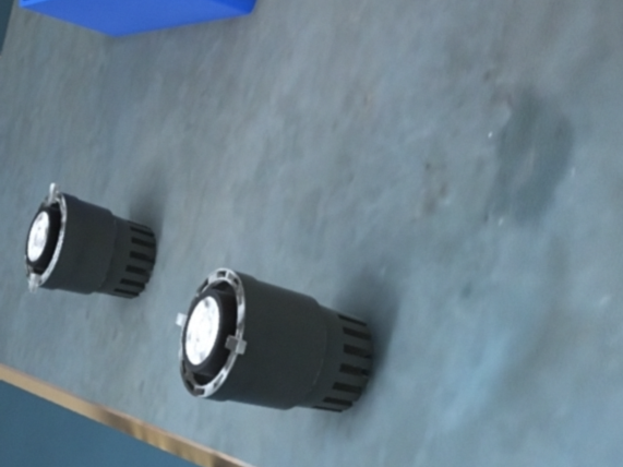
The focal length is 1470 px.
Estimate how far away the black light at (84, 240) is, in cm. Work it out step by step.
Physical size: about 8.3 cm
Endpoints: (27, 236), (156, 245)
Size in pixels = sqrt((156 - 27)^2 + (245 - 236)^2) = 129 px
Depth = focal length * physical size / size in pixels = 1470 * 8.3 / 129 = 94.6 cm
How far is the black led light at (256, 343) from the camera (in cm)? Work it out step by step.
Physical size: about 9.5 cm
Endpoints: (175, 323), (362, 370)
Size in pixels = sqrt((362 - 175)^2 + (370 - 323)^2) = 193 px
Depth = focal length * physical size / size in pixels = 1470 * 9.5 / 193 = 72.4 cm
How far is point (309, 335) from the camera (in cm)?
70.8
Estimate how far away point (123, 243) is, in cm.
96.2
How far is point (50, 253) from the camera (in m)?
0.944
